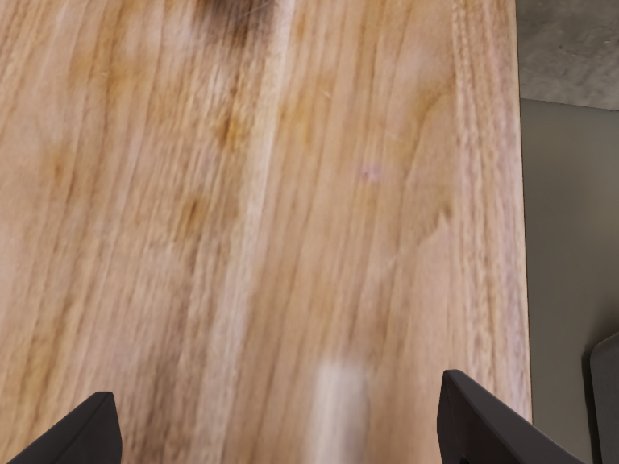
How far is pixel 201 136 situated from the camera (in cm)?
27.3

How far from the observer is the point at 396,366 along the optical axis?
234 millimetres

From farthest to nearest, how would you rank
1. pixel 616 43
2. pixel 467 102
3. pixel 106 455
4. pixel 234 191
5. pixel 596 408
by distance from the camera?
pixel 616 43 > pixel 596 408 > pixel 467 102 > pixel 234 191 > pixel 106 455

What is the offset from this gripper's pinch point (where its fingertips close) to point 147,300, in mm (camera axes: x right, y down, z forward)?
(-57, -5, 127)

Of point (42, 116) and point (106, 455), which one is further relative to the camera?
point (42, 116)

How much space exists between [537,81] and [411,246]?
119.1 cm

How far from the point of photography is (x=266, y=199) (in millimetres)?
261

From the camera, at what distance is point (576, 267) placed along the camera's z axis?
3.975 ft

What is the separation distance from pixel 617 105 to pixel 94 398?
1.46m

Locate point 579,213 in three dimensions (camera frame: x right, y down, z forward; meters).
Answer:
(0.542, -0.036, 1.261)

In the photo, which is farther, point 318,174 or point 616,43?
point 616,43

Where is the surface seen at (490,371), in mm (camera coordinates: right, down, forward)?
(67, 52, 235)

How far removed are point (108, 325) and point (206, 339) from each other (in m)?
0.04

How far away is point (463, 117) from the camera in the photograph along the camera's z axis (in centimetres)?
28.3

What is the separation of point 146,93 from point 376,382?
16.0cm

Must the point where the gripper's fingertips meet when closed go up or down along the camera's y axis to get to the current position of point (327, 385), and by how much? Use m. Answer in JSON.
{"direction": "down", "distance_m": 0.025}

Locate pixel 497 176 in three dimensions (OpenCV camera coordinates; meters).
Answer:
(0.081, -0.024, 0.271)

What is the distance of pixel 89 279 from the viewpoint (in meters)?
0.24

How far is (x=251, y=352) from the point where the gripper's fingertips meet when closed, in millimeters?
122

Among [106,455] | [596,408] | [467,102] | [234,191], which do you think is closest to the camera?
[106,455]

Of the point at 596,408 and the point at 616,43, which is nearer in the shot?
the point at 596,408

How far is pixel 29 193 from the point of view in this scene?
25.7 cm

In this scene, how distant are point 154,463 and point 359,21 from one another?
0.22 meters

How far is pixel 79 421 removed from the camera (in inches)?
3.76

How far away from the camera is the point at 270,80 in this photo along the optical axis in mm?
287

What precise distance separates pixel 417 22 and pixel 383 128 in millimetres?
65

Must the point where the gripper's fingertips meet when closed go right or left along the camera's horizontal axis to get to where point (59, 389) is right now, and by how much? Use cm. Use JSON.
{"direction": "left", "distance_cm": 8.4}
